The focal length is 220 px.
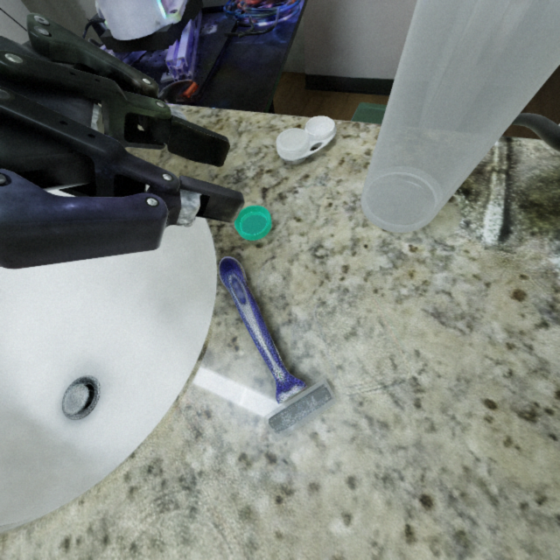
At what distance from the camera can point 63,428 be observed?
303mm

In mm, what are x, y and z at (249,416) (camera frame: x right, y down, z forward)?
(-19, 85, 140)

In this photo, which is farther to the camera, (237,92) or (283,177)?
(237,92)

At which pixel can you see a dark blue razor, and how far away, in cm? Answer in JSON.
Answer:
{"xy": [236, 289], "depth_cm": 15.7}

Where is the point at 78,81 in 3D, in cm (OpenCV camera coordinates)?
(-9.3, -9.2, 10.3)

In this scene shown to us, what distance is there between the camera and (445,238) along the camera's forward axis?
0.547 feet

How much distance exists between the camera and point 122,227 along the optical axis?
0.092m

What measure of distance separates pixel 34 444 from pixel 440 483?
0.449 metres

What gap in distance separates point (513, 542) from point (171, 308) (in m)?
0.361

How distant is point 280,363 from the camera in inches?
5.10

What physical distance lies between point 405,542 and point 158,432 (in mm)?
147

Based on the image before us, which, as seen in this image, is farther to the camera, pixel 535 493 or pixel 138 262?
pixel 138 262

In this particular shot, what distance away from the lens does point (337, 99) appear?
1559 millimetres

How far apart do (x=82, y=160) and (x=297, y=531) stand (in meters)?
0.209

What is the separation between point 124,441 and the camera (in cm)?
27.1

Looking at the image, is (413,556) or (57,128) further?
(413,556)

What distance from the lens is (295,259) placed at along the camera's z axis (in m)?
0.177

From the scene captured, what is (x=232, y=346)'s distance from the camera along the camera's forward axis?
0.158 metres

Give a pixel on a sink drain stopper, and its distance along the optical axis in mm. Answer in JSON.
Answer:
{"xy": [75, 402], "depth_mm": 305}
